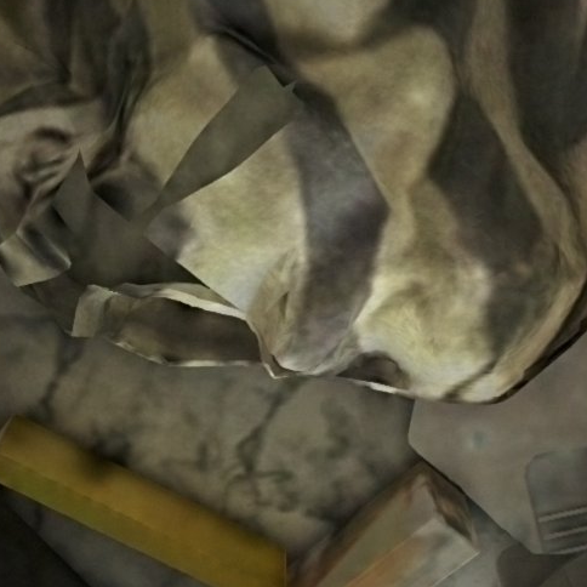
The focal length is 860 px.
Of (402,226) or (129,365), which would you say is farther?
(129,365)

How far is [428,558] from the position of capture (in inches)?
11.79

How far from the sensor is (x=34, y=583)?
0.315 metres

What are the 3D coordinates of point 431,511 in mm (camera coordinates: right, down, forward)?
(47, 74, 293)

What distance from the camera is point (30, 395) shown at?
304 mm

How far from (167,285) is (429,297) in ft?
0.280

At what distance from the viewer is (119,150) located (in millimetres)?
200

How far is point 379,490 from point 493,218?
0.508 ft

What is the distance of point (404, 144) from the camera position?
0.192 m

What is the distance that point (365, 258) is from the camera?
0.196 metres

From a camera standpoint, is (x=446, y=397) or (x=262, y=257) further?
(x=446, y=397)

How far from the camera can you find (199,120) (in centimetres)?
18.2

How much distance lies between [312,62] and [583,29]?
0.266 ft

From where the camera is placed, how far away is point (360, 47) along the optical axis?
18.6 centimetres

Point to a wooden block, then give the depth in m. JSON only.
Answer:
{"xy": [427, 524], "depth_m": 0.293}

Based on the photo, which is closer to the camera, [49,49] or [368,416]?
[49,49]

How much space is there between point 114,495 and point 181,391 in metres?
0.044

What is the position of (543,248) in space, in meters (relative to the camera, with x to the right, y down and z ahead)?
(0.058, -0.011, 0.202)
